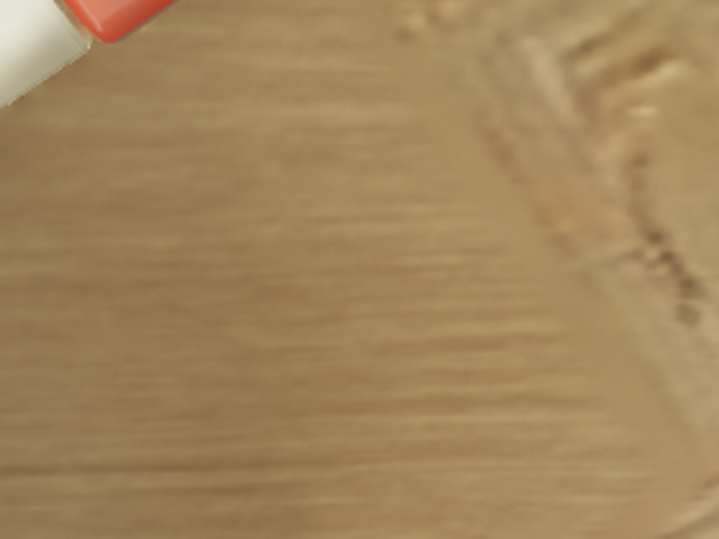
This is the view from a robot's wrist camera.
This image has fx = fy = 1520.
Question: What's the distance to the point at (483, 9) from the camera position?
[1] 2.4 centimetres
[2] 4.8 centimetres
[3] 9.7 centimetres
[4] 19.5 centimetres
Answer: [4] 19.5 centimetres

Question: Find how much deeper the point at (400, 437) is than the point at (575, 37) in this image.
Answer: 3.0 centimetres

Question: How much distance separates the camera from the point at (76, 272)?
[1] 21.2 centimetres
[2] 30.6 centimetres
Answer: [1] 21.2 centimetres

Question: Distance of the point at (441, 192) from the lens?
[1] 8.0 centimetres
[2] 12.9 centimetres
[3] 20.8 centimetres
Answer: [3] 20.8 centimetres

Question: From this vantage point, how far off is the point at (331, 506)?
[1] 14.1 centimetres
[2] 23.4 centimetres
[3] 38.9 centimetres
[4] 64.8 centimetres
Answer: [2] 23.4 centimetres

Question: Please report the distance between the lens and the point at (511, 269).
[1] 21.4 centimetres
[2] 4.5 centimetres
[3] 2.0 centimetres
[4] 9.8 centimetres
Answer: [1] 21.4 centimetres

